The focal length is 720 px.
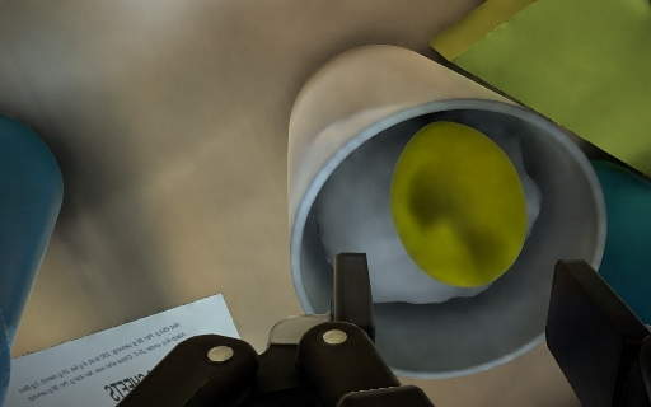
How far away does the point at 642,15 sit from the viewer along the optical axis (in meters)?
0.273

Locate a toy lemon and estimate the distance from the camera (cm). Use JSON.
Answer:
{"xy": [436, 186], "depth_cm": 19.0}

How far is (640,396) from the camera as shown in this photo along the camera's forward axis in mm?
122

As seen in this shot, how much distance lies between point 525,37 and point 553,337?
145 millimetres

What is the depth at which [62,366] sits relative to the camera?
345 millimetres

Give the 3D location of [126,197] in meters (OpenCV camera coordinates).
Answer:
(-0.087, -0.003, 0.316)

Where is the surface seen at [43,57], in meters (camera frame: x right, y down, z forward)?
(-0.112, -0.058, 0.287)

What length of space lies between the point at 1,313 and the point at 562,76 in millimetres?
214

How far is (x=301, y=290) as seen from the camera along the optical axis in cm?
20.8

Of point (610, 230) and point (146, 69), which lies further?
point (146, 69)

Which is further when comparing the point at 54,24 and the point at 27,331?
the point at 27,331

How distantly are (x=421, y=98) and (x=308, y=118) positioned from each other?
0.062 meters

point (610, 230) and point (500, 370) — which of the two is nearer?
point (610, 230)

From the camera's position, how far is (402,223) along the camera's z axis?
0.200 meters

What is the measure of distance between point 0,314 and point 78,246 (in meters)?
0.128

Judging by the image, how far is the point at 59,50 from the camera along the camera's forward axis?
0.287 meters

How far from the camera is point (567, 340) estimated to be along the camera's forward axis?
0.504ft

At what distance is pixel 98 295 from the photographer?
0.333 metres
